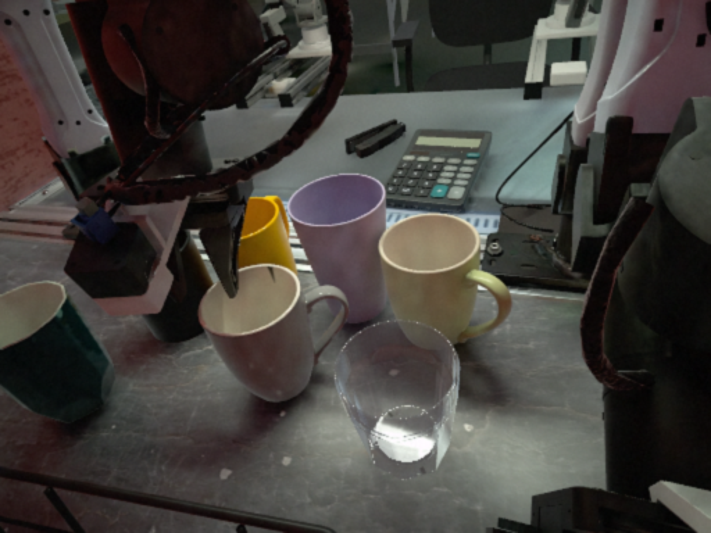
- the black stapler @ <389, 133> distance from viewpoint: 29 inches
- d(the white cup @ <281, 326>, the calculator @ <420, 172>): 14 inches
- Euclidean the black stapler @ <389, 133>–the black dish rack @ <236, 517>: 25 inches
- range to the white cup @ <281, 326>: 13 inches
